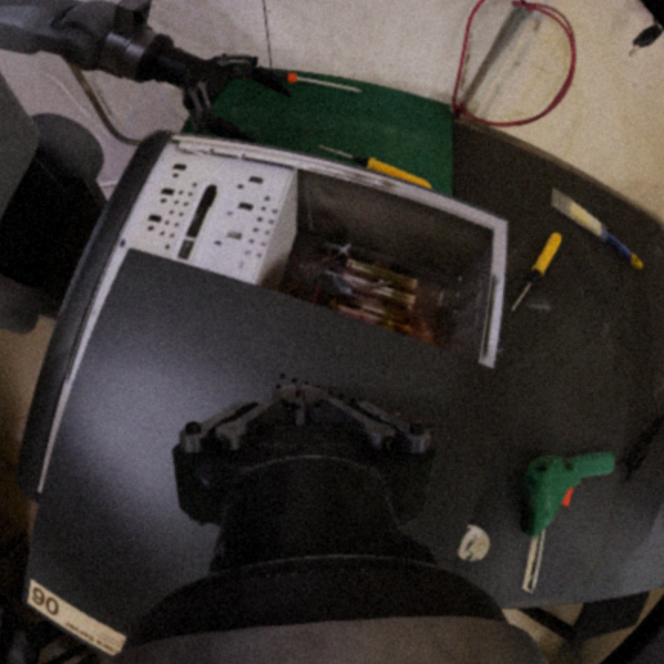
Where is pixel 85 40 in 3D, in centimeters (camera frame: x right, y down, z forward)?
(-27.9, -36.7, 26.2)

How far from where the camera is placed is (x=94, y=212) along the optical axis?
0.40 m

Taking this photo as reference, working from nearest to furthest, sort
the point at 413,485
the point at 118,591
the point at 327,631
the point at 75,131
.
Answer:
the point at 327,631 < the point at 413,485 < the point at 118,591 < the point at 75,131

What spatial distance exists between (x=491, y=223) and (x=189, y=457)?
0.32 m

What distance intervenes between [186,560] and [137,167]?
344 mm

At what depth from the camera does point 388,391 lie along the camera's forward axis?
26.2 cm

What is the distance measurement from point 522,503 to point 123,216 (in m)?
0.56

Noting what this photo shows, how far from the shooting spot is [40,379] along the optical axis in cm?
23.2

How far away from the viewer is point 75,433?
226mm

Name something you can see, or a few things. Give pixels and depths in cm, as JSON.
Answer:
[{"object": "grey computer case", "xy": [448, 272], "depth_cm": 44.2}, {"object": "blue handled paint brush", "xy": [563, 207], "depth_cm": 51.3}]

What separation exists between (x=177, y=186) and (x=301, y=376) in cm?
20.1

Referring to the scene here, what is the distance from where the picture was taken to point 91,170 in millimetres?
356

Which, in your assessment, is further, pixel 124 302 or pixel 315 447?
pixel 124 302

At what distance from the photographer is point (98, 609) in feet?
0.63

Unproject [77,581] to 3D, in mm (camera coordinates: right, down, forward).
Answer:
(-204, 213, 195)

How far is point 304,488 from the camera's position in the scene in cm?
7.5

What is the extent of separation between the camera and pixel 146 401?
239 millimetres

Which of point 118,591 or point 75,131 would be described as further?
point 75,131
